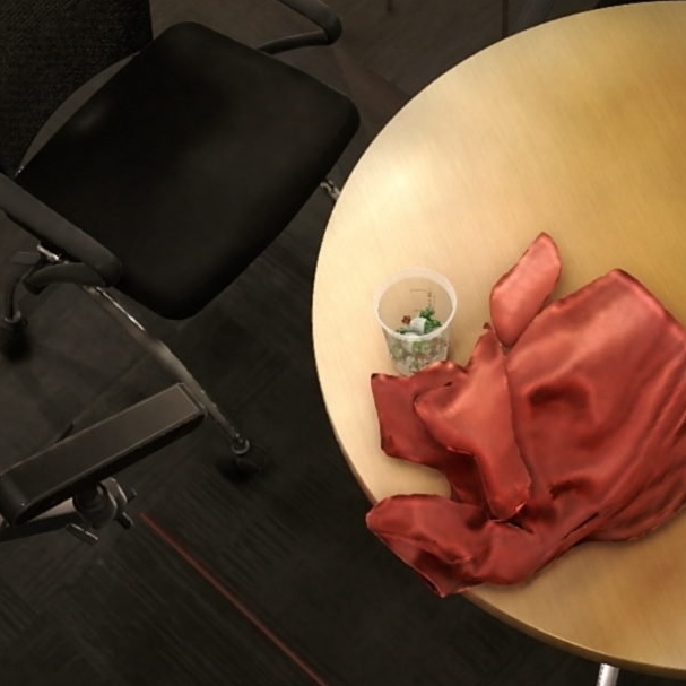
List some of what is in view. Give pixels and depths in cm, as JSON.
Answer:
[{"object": "red cloth", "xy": [530, 493], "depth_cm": 142.8}, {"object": "cup", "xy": [422, 292], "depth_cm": 153.6}]

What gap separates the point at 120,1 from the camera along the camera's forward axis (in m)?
2.143

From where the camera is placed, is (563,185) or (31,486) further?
(563,185)

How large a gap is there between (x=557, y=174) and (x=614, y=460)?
0.431m

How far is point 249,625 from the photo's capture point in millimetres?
2200

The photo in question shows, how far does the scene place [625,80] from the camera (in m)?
1.763

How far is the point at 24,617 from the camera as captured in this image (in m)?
2.243

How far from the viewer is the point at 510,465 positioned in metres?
1.409

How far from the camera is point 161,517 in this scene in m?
2.314

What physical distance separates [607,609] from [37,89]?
4.037ft

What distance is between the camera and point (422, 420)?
1.449 meters

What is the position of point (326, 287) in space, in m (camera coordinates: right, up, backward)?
(-0.021, 0.067, -1.641)

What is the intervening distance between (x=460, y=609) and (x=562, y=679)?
0.647 feet

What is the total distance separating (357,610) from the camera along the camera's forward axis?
2196 millimetres

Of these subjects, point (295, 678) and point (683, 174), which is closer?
point (683, 174)

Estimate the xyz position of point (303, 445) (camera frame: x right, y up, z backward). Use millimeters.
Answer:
(-69, -181, -2358)

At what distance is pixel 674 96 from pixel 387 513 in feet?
2.286

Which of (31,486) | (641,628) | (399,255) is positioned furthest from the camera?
(399,255)
